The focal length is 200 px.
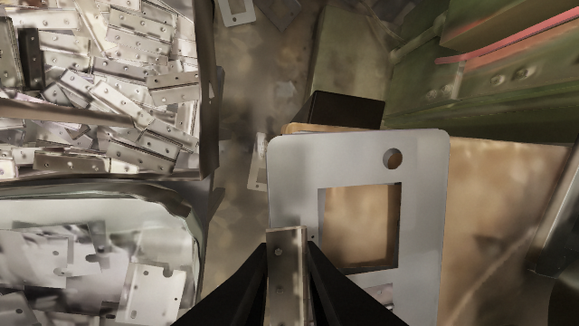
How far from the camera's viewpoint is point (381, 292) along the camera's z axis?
0.521ft

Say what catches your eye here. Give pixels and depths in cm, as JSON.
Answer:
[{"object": "pale green bin", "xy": [149, 191], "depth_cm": 20.8}, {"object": "silver perforated panel", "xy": [288, 164], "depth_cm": 13.4}, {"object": "folded hinge", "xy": [283, 273], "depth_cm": 10.6}]

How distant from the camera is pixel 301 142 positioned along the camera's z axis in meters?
0.133

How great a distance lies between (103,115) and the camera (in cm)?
22.6

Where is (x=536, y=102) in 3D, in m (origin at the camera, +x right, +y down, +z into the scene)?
(0.527, -0.129, 0.420)

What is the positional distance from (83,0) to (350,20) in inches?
35.82

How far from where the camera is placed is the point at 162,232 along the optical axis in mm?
267

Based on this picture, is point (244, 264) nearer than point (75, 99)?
Yes

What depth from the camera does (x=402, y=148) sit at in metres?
0.145

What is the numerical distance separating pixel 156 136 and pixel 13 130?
0.170 meters

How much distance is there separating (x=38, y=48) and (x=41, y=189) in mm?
172

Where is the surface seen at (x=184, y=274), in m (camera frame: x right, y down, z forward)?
(-0.141, 0.150, 0.263)

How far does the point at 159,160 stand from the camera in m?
0.246

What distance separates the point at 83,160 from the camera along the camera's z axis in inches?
8.94

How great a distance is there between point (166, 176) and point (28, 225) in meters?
0.181

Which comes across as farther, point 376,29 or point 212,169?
point 376,29

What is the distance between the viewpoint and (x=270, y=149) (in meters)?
0.131

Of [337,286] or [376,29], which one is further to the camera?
[376,29]
